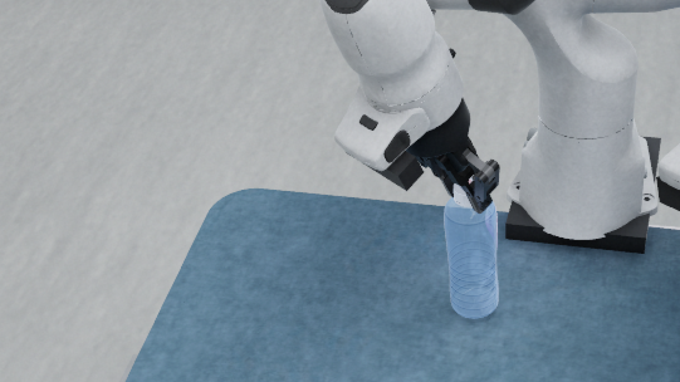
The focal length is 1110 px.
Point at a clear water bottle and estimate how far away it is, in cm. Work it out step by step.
Location: (477, 261)
Opposite edges: (447, 258), (496, 257)
Apparent span = sqrt((496 - 447)**2 + (258 - 257)**2) = 49 px
Real span ~ 5.4 cm
Depth = focal length * real span / apparent span = 1110 * 5.4 / 49 = 122.3 cm
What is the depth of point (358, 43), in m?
0.95
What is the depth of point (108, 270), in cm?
258.5
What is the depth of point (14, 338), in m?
2.46
